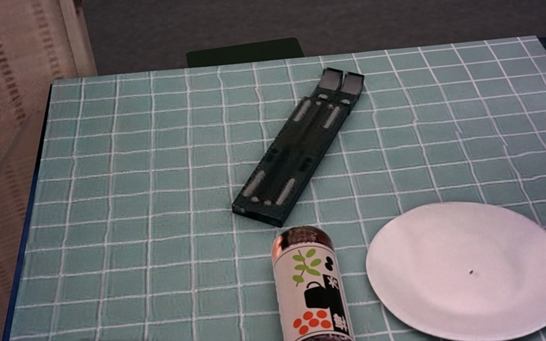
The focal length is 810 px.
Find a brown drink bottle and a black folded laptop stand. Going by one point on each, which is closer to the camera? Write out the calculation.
Brown drink bottle: at (303, 300), depth ≈ 72.4 cm
Black folded laptop stand: at (305, 135), depth ≈ 97.4 cm
Depths: 72.4 < 97.4
Closer to the camera: brown drink bottle
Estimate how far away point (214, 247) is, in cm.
85.9
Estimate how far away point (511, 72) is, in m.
1.08
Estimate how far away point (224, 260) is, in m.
0.84
